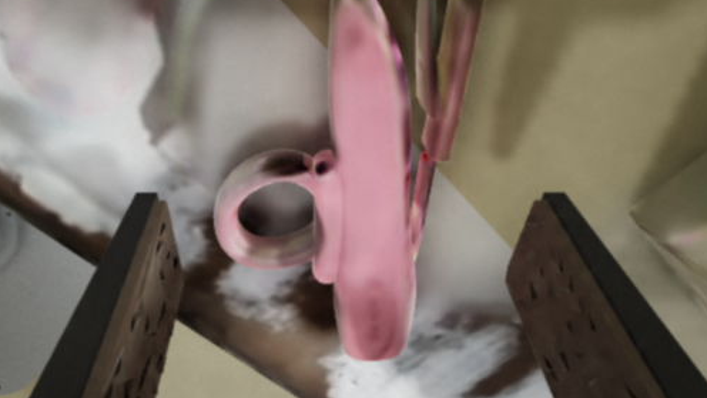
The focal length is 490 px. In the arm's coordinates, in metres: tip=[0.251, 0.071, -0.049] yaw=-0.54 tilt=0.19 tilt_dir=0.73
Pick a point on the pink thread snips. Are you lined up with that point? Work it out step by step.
Pink thread snips: at (361, 236)
Spot straight below the gripper: (339, 209)
Gap right in the image ≈ 0.004 m
Gap up in the image ≈ -0.005 m
Image right, in the arm's axes = (cos(yaw), sin(yaw)) = (cos(-0.54), sin(-0.54)) = (0.858, -0.514)
Image up, in the arm's axes = (-sin(yaw), cos(yaw)) = (0.514, 0.858)
Move = gap right × image right + gap up × image up = 0.004 × (0.858, -0.514) + (-0.005) × (0.514, 0.858) = (0.001, -0.006) m
Target = tip + move = (0.251, 0.071) + (0.001, -0.006) = (0.252, 0.065) m
Distance to move = √(0.001² + (-0.006)²) = 0.006 m
Lined up (within 0.02 m)? 0.006 < 0.02, so yes
